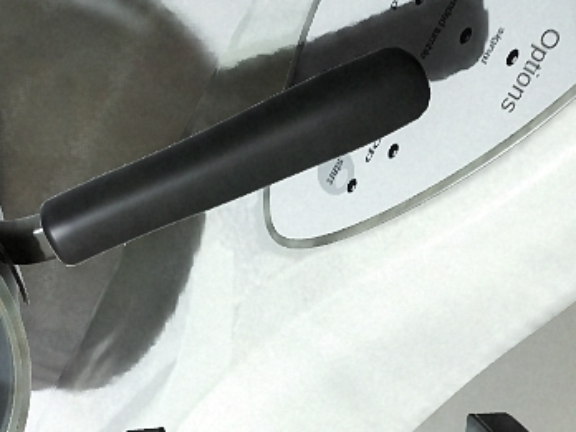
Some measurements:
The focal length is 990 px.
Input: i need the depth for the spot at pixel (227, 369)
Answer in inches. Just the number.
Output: 16.6
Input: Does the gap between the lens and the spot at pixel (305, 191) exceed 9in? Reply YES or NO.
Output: YES.
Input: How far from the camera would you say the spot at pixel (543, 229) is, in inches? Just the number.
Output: 14.5
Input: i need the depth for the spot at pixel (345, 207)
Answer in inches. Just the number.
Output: 15.5
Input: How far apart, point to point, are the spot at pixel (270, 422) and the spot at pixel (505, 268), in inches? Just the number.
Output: 5.1
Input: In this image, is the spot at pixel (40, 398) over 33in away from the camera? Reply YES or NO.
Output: NO.
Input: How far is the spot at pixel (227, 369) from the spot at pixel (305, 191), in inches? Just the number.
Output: 3.3
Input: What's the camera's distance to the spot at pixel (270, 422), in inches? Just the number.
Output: 17.4
